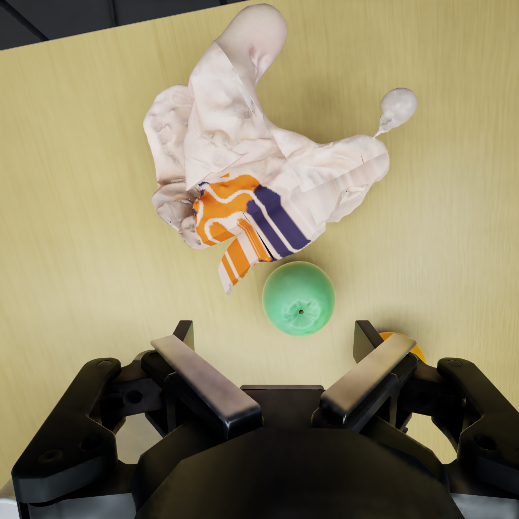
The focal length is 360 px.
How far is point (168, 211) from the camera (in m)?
0.295
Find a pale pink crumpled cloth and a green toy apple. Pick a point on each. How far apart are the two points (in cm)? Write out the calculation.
Pale pink crumpled cloth: at (196, 138), depth ≈ 27.9 cm
Green toy apple: at (285, 301), depth ≈ 34.8 cm
Offset across the image ≈ 15.5 cm
Depth offset = 34.8 − 27.9 = 6.9 cm
Distance = √(offset across the image² + depth offset²) = √(15.5² + 6.9²) = 17.0 cm
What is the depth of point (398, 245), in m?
0.408
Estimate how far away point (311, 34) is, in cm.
35.6
